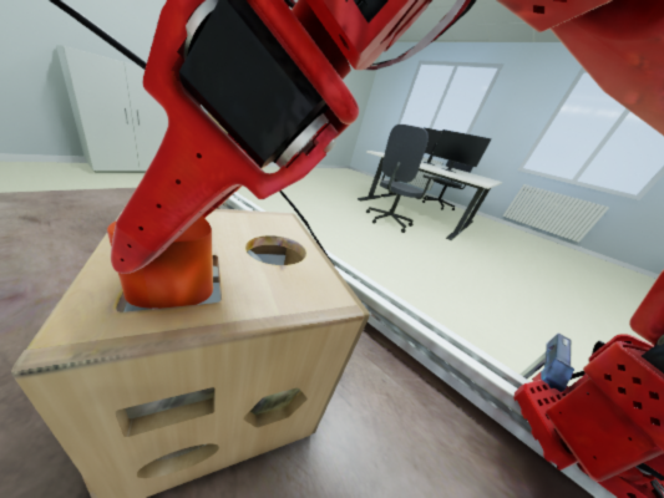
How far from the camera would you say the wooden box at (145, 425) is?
101 millimetres

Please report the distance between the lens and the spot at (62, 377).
67 millimetres

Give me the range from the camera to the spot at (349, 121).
64 millimetres

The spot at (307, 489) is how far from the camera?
162 millimetres

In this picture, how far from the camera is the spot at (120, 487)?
114 millimetres

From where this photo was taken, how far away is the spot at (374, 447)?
199 millimetres

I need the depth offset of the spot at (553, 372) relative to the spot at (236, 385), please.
133 millimetres

